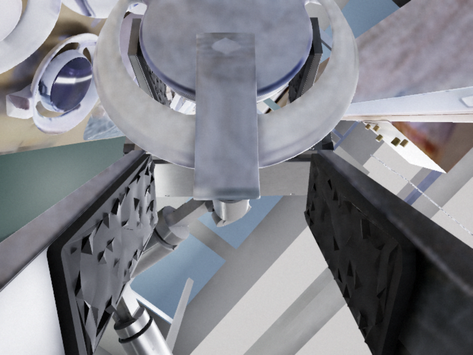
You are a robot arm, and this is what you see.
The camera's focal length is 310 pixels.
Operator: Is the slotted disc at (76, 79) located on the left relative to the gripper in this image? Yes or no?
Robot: yes
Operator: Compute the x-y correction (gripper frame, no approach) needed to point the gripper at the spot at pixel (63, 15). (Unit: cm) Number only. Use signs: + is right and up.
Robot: -17.8, 8.9
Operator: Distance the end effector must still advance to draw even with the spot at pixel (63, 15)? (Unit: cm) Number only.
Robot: 28.2
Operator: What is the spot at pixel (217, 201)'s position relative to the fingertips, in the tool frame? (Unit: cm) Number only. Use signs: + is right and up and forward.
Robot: -1.6, -10.5, 22.9
